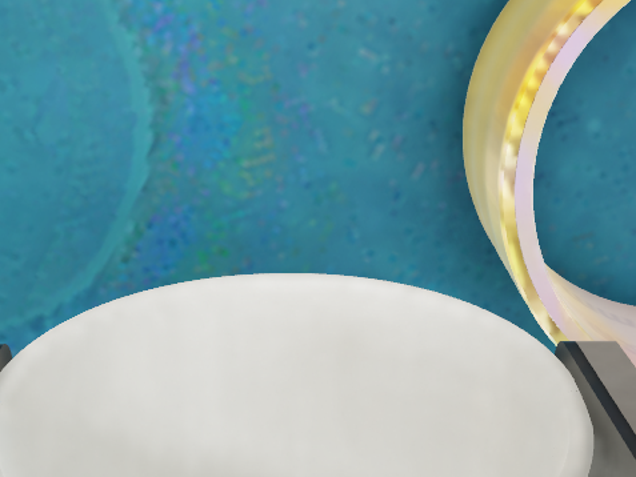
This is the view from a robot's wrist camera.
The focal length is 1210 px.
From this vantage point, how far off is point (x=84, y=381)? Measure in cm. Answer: Around 16.0 cm.
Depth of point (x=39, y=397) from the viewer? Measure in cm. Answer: Around 15.1 cm.
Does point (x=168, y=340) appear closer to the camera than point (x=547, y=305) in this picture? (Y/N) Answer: Y.
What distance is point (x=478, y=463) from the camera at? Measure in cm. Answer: Around 16.4 cm.
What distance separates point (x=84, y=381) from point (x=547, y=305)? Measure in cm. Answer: Around 8.8 cm.
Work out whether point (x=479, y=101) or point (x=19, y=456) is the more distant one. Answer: Point (x=479, y=101).
